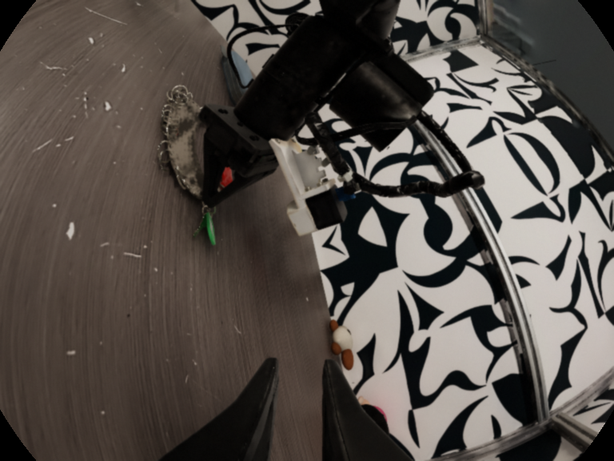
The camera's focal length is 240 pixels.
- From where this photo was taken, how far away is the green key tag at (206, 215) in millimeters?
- 250mm.
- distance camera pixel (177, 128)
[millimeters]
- 243mm.
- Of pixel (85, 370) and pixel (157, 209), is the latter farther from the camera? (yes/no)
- Yes.
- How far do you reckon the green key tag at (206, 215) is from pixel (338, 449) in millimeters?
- 248mm.
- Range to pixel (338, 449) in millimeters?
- 43mm.
